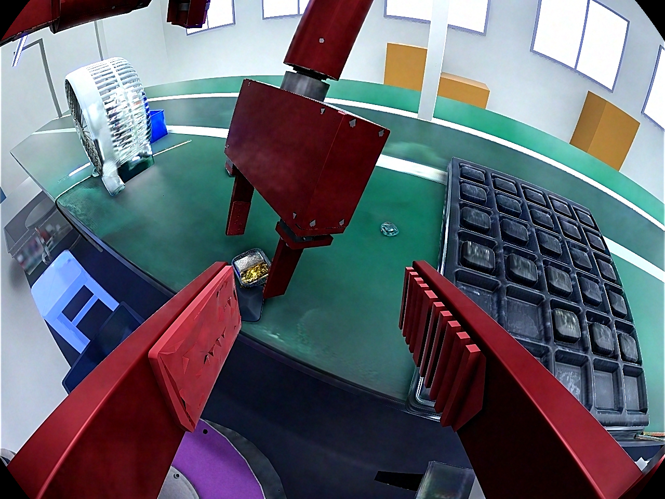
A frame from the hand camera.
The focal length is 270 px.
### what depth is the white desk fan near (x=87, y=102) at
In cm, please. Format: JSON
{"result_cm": 26.0}

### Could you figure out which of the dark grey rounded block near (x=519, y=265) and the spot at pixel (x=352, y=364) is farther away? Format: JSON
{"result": "dark grey rounded block near (x=519, y=265)"}

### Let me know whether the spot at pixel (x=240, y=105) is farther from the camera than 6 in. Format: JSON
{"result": true}

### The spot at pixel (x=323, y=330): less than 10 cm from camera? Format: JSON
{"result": false}

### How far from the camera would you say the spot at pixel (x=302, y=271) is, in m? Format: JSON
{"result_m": 0.290}

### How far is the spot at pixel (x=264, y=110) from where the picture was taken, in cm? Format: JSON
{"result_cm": 19.4}

